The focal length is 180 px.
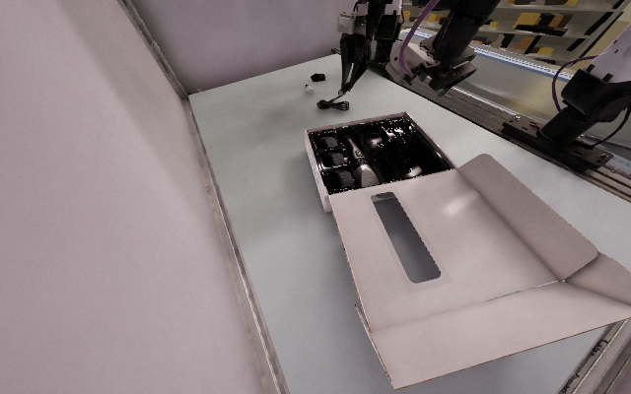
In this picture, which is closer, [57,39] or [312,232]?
[57,39]

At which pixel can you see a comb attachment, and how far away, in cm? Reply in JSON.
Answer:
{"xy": [335, 159], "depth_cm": 41.1}

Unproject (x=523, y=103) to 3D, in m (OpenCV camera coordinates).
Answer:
(0.644, -0.289, 0.572)

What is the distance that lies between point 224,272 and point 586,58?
2.817 ft

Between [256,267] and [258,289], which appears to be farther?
[256,267]

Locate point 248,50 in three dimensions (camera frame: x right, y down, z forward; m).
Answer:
(-0.278, -0.611, 0.769)

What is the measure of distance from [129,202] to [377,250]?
297 mm

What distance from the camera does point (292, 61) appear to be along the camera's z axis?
0.883 metres

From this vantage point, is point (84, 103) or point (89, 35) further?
point (89, 35)

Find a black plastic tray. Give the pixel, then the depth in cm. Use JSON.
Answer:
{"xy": [394, 143], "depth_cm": 42.9}

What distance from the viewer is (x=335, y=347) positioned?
0.861 ft

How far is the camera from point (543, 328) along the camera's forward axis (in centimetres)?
18.6

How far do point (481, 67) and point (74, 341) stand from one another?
3.835 feet

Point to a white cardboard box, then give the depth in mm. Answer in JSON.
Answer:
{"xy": [438, 325], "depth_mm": 211}

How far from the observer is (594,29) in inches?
44.34

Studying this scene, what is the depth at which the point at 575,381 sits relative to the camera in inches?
9.75

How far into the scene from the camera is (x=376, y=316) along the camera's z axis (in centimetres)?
22.7

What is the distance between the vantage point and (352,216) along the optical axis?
31.1 centimetres

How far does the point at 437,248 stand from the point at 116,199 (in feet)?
1.242

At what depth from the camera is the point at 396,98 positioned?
63.6 centimetres
